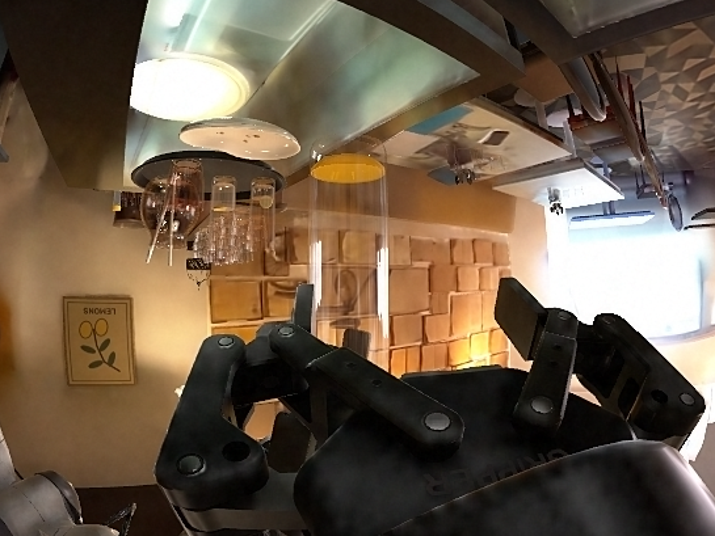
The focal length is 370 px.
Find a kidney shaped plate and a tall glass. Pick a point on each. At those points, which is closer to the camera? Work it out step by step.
Kidney shaped plate: pixel (218, 139), depth ~ 55.9 cm
Tall glass: pixel (266, 224), depth ~ 81.0 cm
Compare the depths: 55.9 < 81.0
Closer to the camera: kidney shaped plate
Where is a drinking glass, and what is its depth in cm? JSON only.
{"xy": [190, 174], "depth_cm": 66.6}
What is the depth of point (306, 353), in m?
0.100
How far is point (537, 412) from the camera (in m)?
0.066
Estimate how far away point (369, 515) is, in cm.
5.4
